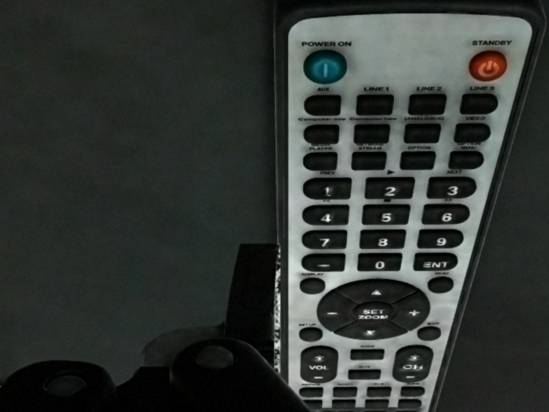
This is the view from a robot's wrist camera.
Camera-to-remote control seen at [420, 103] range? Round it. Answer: ~18cm
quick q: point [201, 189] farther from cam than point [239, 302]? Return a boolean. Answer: True
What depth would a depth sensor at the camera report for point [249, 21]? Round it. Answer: ~19cm
